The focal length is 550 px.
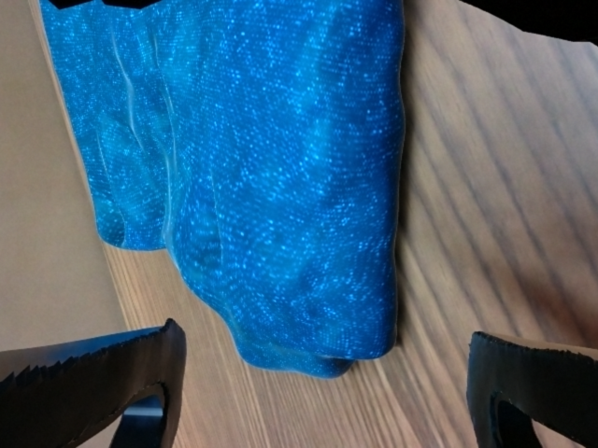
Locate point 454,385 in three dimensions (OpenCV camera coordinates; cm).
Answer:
(4.9, 5.1, 17.1)

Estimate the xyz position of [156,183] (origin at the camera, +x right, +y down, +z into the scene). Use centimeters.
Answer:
(-7.1, -2.0, 27.4)

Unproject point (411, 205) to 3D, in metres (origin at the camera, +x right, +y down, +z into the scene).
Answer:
(0.036, -0.006, 0.173)

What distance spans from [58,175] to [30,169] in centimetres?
1.9

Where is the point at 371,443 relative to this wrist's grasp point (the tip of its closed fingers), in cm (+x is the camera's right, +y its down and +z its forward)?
(2.2, 5.7, 10.4)

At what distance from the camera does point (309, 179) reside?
0.161m

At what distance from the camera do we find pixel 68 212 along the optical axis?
1.356 feet

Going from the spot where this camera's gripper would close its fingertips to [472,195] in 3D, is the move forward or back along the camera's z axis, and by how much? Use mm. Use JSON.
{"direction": "forward", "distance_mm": 51}

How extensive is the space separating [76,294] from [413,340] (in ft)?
0.955

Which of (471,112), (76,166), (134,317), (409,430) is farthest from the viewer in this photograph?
(76,166)

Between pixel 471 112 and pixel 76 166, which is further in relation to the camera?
pixel 76 166

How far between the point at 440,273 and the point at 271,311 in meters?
0.057

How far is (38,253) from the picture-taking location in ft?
1.285

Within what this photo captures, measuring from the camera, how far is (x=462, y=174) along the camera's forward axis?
0.156 metres

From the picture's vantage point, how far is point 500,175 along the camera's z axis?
0.147m

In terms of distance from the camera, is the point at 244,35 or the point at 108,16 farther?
the point at 108,16

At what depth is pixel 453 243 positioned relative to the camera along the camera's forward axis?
16.2 cm

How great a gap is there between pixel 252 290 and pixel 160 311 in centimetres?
18.1

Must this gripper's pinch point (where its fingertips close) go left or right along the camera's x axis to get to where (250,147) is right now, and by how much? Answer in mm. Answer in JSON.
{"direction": "left", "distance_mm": 21}

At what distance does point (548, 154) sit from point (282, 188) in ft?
0.248

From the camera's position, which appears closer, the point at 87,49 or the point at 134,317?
the point at 87,49

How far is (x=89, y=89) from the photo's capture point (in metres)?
0.278

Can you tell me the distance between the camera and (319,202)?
0.533 ft

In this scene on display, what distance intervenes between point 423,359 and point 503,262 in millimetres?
47

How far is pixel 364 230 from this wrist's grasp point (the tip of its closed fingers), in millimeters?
69

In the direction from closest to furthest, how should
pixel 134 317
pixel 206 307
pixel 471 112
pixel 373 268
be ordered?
pixel 471 112 < pixel 373 268 < pixel 206 307 < pixel 134 317

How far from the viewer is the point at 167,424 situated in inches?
3.54
